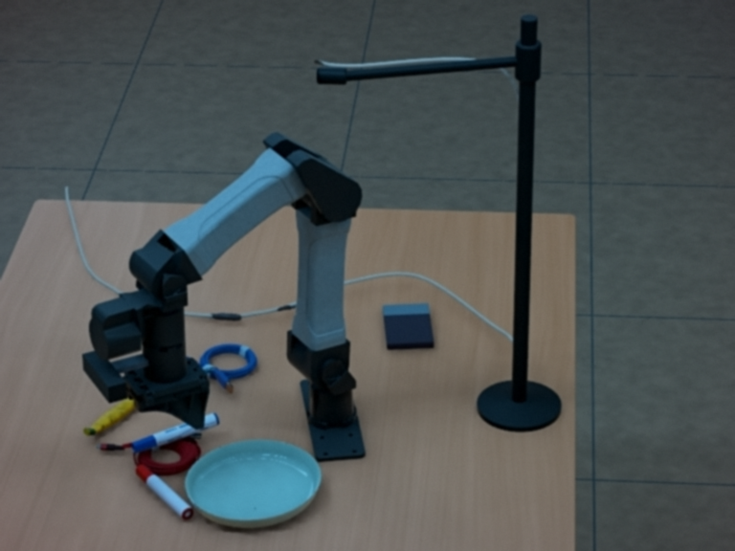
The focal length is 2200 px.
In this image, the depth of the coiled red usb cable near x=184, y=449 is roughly 9.9 ft.
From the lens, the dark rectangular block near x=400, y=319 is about 10.8 ft away.
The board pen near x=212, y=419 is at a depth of 10.0 ft.
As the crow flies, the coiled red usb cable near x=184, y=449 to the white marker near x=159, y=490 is 0.4 ft.
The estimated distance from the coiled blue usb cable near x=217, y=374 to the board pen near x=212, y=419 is 0.4 ft.
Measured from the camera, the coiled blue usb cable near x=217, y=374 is 10.4 ft away.
